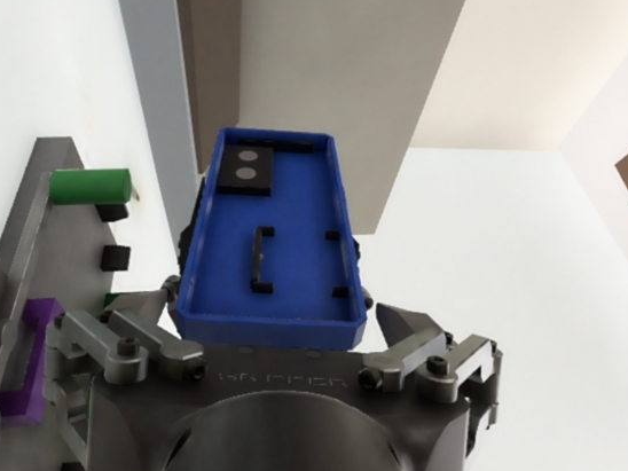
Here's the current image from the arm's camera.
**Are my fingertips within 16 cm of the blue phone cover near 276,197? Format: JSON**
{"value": true}

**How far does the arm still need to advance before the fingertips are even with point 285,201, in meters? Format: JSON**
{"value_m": 0.061}

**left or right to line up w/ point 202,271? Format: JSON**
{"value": "left"}

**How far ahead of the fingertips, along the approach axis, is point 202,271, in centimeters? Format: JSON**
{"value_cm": 0.8}

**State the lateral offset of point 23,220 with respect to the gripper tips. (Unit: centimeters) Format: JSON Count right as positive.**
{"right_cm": -12.6}

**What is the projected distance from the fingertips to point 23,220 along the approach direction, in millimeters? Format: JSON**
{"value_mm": 8}

